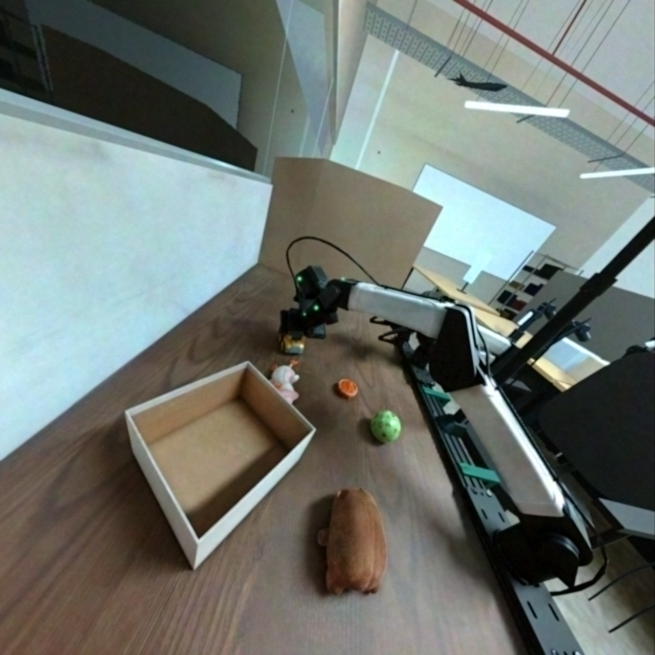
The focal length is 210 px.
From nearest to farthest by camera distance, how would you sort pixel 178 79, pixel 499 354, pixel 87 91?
pixel 87 91 < pixel 178 79 < pixel 499 354

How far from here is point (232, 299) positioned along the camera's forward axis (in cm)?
77.2

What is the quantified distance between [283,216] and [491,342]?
1.019 meters

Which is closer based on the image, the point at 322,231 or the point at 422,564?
the point at 422,564

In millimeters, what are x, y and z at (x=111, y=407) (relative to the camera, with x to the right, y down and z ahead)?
(-366, 135, 362)

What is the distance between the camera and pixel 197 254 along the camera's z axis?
0.557 m

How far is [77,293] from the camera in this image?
0.297m

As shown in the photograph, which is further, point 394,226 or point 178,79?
point 394,226

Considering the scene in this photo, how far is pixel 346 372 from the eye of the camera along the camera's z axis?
2.147 ft

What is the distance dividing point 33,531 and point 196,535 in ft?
0.550

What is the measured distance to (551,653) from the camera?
27.6 centimetres

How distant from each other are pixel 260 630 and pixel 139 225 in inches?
22.61

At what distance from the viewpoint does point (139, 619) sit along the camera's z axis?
216mm

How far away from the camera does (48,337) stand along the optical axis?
27.9 cm

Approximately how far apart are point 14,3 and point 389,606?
2.566ft

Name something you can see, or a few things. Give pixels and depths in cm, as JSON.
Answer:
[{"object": "brown animal toy", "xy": [356, 529], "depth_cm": 27.4}, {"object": "green patterned ball", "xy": [386, 428], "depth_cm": 46.0}, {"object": "open box", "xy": [201, 463], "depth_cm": 33.9}]

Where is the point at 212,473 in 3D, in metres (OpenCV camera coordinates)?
(-0.180, 0.228, 0.333)

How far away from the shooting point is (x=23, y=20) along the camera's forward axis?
0.690ft
